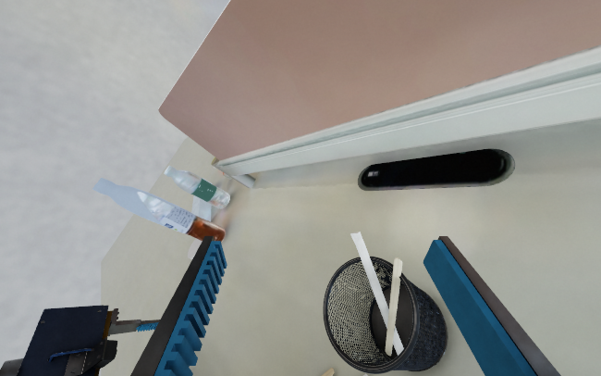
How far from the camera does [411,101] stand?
0.243 m

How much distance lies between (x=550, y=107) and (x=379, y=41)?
0.489ft

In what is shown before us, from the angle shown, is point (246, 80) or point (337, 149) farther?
point (337, 149)

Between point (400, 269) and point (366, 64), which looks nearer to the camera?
point (400, 269)

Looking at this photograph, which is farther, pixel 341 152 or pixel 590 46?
pixel 341 152

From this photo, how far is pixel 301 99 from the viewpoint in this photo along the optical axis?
0.984 feet

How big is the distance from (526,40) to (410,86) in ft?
0.274

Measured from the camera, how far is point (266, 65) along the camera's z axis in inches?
10.58

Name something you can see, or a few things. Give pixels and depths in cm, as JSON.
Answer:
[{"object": "black mesh cup", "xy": [415, 339], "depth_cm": 16.9}, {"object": "green label water bottle", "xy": [198, 182], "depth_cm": 69.6}, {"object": "white wrapped stick", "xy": [360, 244], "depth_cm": 22.2}, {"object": "glossy black bar", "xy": [468, 165], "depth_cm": 29.9}, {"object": "drink bottle", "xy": [161, 216], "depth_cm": 54.9}, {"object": "beige stick", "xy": [396, 270], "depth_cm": 19.7}]

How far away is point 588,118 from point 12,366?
0.636 meters

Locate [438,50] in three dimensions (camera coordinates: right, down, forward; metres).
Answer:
(0.117, -0.118, 0.189)

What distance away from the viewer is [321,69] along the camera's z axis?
247 mm

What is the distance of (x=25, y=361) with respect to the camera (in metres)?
0.275

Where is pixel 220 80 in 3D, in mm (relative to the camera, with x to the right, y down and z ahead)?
(-119, -160, 324)

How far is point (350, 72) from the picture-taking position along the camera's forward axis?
238 mm

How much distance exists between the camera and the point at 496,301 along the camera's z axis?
7.5 centimetres

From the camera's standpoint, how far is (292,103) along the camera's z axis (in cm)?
31.3

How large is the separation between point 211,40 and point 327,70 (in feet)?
0.484
